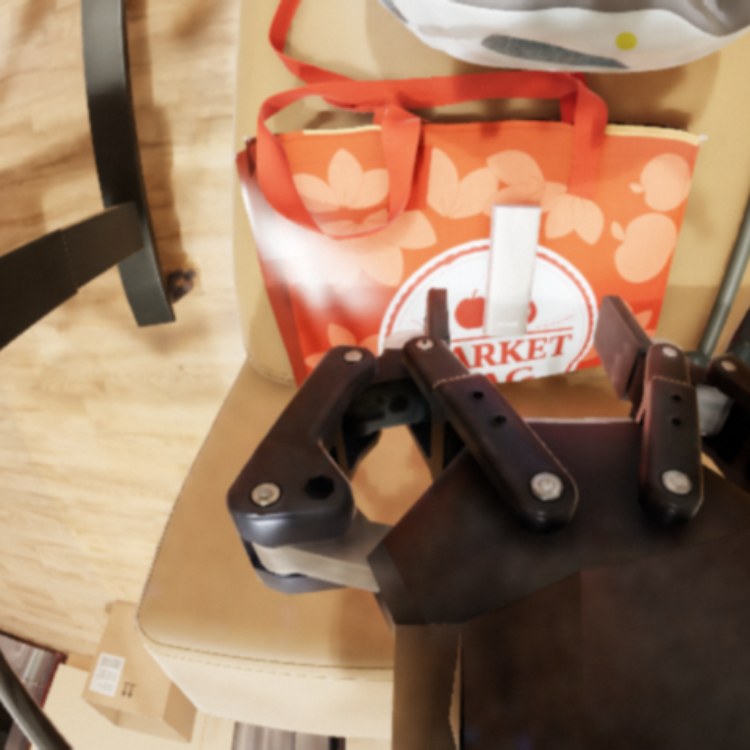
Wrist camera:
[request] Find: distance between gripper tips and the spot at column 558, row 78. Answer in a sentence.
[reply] The straight-line distance between the gripper tips and the spot at column 558, row 78 is 178 millimetres.
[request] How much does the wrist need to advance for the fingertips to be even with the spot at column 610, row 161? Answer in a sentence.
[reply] The axial distance from the jaws to the spot at column 610, row 161 is 137 millimetres.
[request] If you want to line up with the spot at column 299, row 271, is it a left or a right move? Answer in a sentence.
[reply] Relative to the gripper, the spot at column 299, row 271 is on the left.
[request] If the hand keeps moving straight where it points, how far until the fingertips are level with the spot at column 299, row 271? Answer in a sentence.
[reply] To be level with the spot at column 299, row 271, the gripper must still advance 123 millimetres.
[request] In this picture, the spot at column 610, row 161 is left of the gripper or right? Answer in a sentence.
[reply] The spot at column 610, row 161 lies to the gripper's right.
